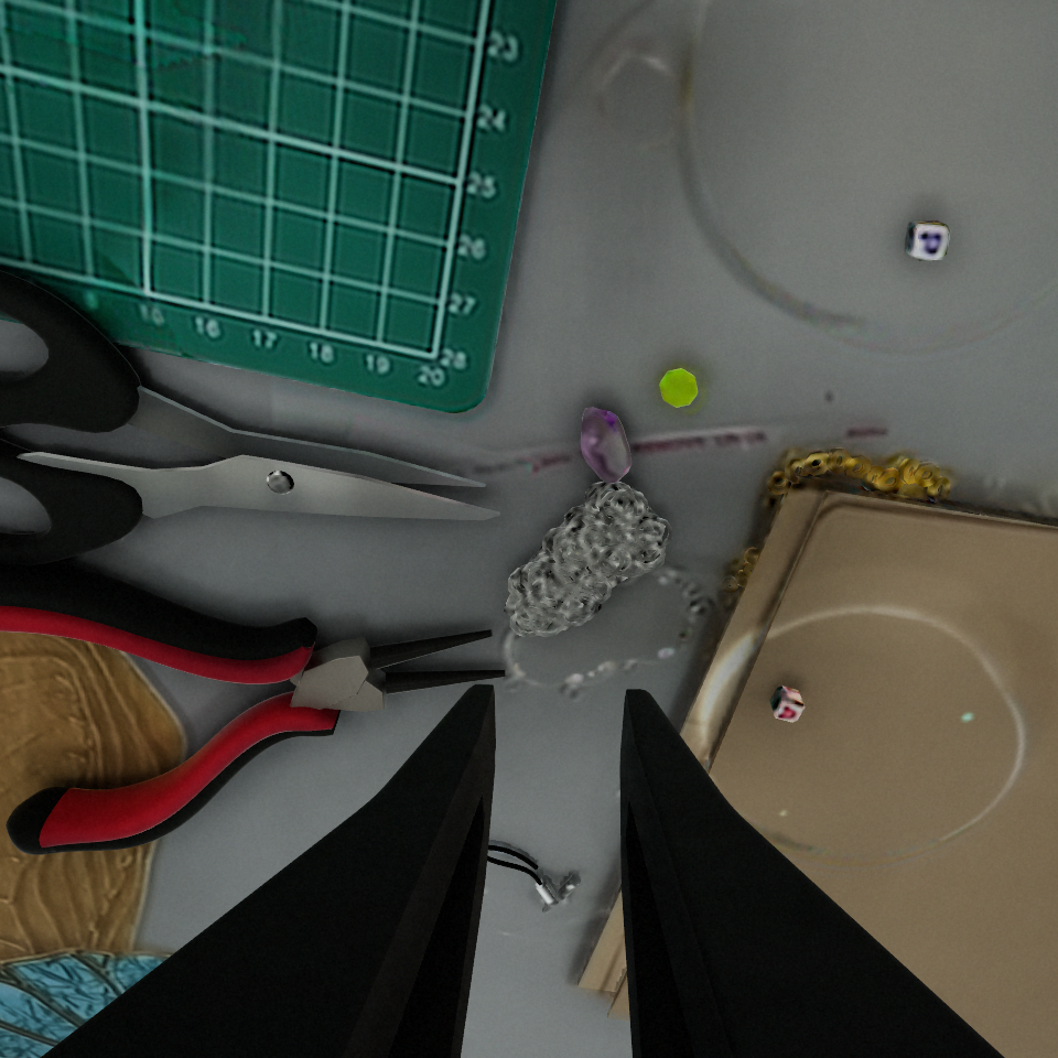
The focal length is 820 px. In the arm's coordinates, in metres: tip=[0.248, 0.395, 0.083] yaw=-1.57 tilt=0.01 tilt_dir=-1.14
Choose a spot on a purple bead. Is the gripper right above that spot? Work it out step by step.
Purple bead: at (596, 435)
Where the gripper would land: (565, 518)
Gap right in the picture ≈ 0.005 m
Gap up in the picture ≈ 0.020 m
Picture right, in the arm's axes = (cos(yaw), sin(yaw)) = (cos(-1.57), sin(-1.57)) = (0.001, -1.000)
Picture up, in the arm's axes = (-sin(yaw), cos(yaw)) = (1.000, 0.001)
Move = gap right × picture right + gap up × picture up = 0.005 × (0.001, -1.000) + 0.020 × (1.000, 0.001) = (0.020, -0.005) m
New position = tip + move = (0.248, 0.395) + (0.020, -0.005) = (0.268, 0.390) m
Distance to move = √(0.020² + (-0.005)²) = 0.021 m
Lined up (within 0.02 m)? 0.021 ≥ 0.02, so no
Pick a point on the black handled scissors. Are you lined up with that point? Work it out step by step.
Black handled scissors: at (99, 385)
Where the gripper would land: (565, 518)
Gap right in the picture ≈ -0.083 m
Gap up in the picture ≈ 0.028 m
Picture right, in the arm's axes = (cos(yaw), sin(yaw)) = (cos(-1.57), sin(-1.57)) = (0.001, -1.000)
Picture up, in the arm's axes = (-sin(yaw), cos(yaw)) = (1.000, 0.001)
Move = gap right × picture right + gap up × picture up = -0.083 × (0.001, -1.000) + 0.028 × (1.000, 0.001) = (0.028, 0.083) m
New position = tip + move = (0.248, 0.395) + (0.028, 0.083) = (0.276, 0.478) m
Distance to move = √(0.028² + 0.083²) = 0.088 m
Lined up (within 0.02 m)? 0.088 ≥ 0.02, so no
